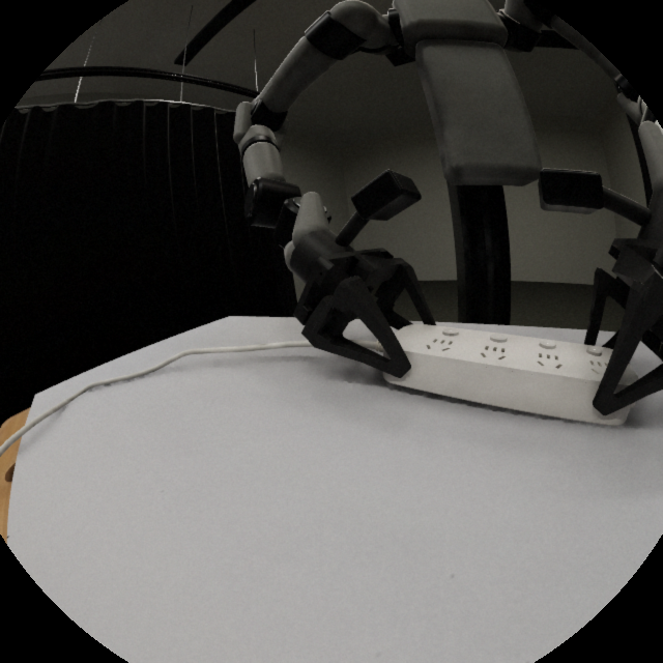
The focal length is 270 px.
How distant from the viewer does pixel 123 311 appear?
1172 millimetres

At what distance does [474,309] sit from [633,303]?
16.75 inches

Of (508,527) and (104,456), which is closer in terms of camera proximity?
(508,527)

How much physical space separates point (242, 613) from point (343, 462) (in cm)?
9.7

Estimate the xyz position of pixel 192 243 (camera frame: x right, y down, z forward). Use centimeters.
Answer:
(-87.8, -55.2, 146.9)

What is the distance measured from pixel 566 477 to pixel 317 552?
12.6cm

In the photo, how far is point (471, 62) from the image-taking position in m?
0.232

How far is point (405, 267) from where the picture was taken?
24.3cm

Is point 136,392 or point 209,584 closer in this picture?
point 209,584

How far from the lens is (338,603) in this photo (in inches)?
2.37

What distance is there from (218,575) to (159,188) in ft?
5.947

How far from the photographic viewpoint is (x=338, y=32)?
0.220 m

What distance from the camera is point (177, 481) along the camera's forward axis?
12.6cm

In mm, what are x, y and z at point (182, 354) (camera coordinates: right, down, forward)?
(-196, 31, 315)

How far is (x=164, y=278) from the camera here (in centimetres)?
134.4

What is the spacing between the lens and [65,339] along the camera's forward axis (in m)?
0.894

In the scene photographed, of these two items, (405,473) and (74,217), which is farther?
(74,217)
